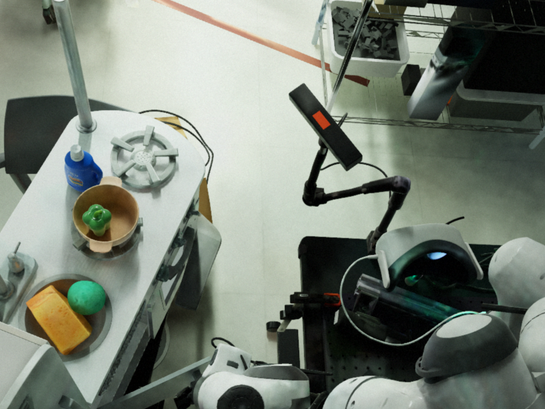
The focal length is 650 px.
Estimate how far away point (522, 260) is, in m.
1.011
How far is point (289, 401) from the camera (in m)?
1.045
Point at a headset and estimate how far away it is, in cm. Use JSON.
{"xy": [427, 251], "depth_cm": 130.8}
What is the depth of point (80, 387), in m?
1.136
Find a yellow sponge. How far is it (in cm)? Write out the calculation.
Pixel: (58, 326)
Endpoints: (40, 291), (79, 343)
Size in the image = sqrt((79 - 40)^2 + (343 - 291)^2) = 65 px
Actual size: about 11.5 cm
Distance from the camera = focal length * actual size / size in the image = 650 * 11.5 / 65 = 115.0 cm
